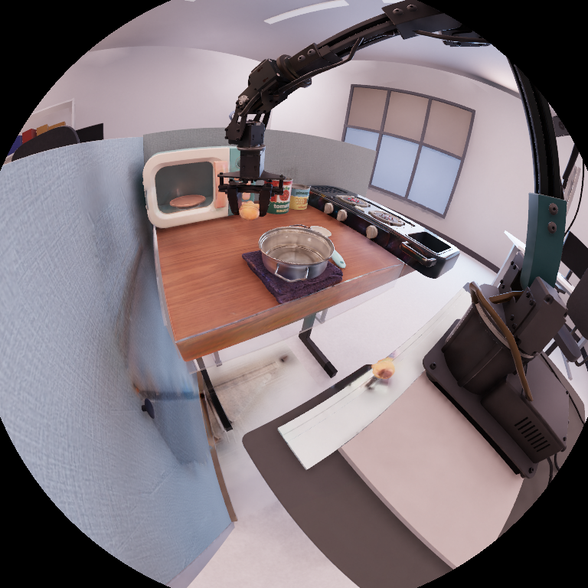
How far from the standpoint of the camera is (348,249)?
38.8 cm

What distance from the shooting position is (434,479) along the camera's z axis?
0.106 m

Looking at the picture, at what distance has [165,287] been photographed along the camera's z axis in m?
0.249

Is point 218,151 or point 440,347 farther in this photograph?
point 218,151

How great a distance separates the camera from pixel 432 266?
34.1 cm

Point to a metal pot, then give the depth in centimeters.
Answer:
(278, 245), 32.2 centimeters

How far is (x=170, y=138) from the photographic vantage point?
33.9cm

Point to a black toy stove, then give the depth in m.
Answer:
[325,199], 0.513 m

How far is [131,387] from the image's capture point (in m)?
0.225

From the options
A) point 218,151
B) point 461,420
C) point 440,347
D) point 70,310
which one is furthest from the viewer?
point 218,151

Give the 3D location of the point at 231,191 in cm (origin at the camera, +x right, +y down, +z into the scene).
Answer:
(-9.1, -15.1, 28.9)

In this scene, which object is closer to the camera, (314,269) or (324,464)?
(324,464)

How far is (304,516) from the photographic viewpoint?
96 millimetres

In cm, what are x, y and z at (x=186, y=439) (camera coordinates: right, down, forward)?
(-25.7, 34.9, 40.0)

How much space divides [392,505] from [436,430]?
80 mm

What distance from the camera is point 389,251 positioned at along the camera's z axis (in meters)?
0.408

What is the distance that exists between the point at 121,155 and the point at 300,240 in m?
0.332

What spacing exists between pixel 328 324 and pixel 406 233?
900 mm

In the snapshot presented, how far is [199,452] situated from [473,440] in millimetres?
640
